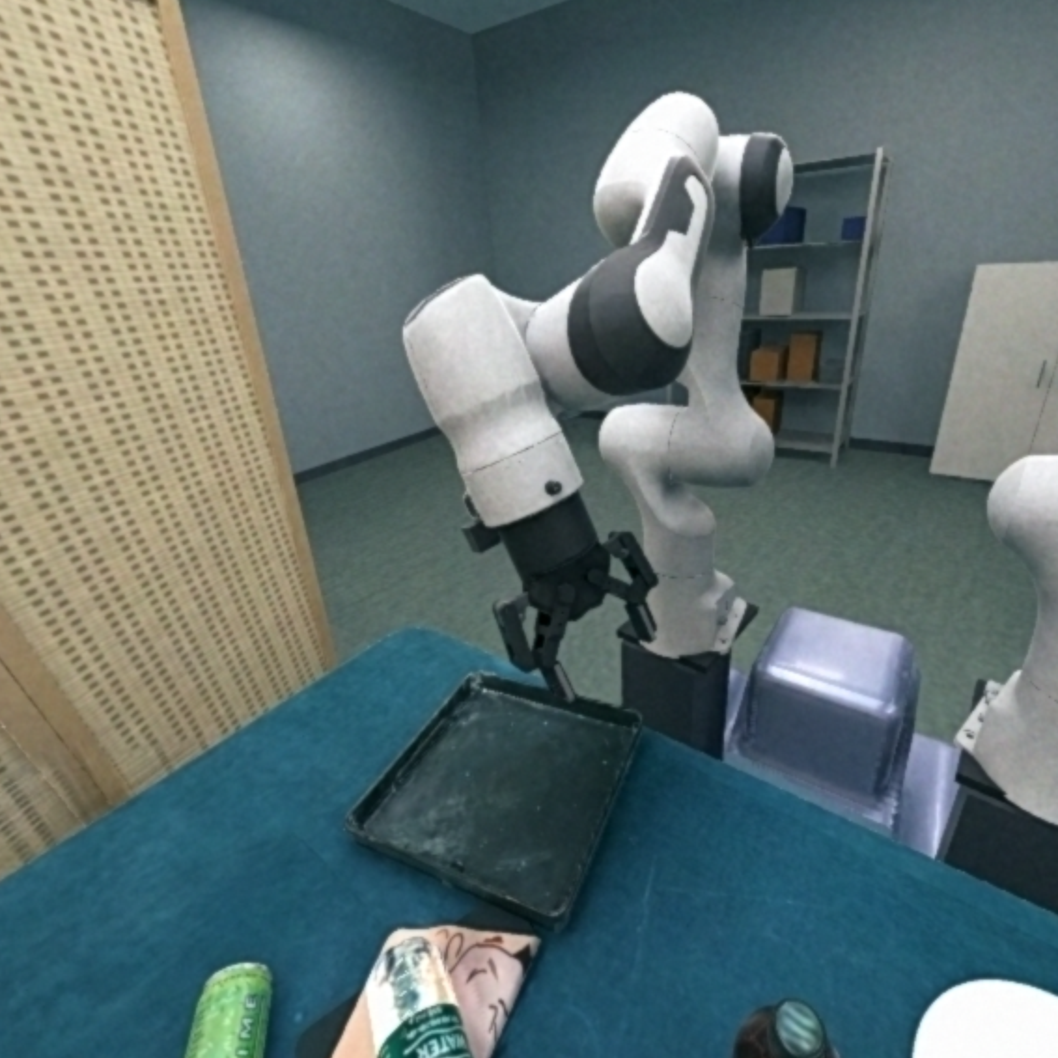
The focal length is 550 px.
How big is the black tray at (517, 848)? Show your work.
Physical size: about 28.5 cm
Edge pixels: (449, 887), (531, 683)
Size in the image = sqrt((531 - 449)^2 + (887 - 683)^2) = 220 px
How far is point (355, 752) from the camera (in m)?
0.746
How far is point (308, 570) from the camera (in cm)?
117.2
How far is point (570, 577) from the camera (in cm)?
45.7
